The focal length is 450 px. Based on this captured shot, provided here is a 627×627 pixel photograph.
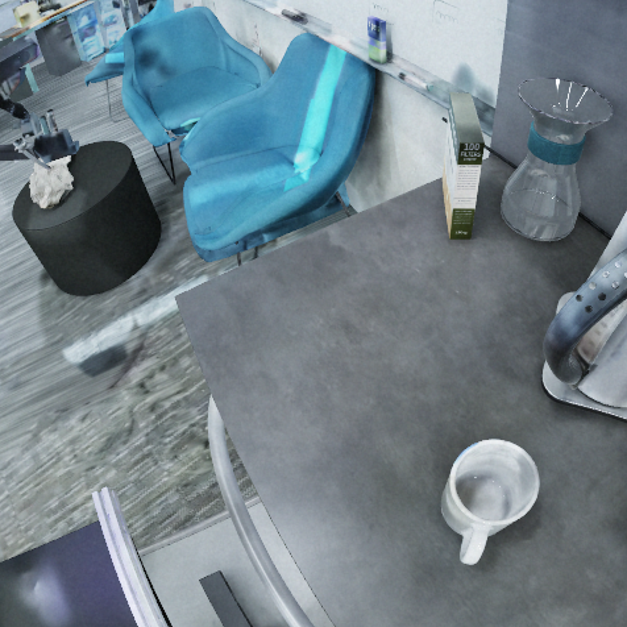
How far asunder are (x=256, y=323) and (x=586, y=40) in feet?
1.936

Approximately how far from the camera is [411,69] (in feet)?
3.487

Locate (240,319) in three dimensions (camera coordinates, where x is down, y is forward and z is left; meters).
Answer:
(0.009, 0.592, 0.096)

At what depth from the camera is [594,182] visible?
56.2 cm

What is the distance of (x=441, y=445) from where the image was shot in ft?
1.488

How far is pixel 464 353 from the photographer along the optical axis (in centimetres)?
51.5

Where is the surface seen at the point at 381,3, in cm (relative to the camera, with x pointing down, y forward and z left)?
(-84.9, 102.3, -16.5)

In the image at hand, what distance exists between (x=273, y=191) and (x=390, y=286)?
2.507 ft

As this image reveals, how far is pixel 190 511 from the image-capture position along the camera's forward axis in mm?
1279

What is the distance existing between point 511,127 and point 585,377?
472 millimetres

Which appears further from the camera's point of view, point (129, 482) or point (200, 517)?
point (129, 482)

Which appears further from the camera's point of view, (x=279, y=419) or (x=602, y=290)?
(x=279, y=419)

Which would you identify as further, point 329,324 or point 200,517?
point 200,517

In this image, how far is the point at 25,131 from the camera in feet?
1.915

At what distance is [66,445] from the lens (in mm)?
1449

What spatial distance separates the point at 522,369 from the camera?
0.488 m

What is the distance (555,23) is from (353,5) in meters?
0.891
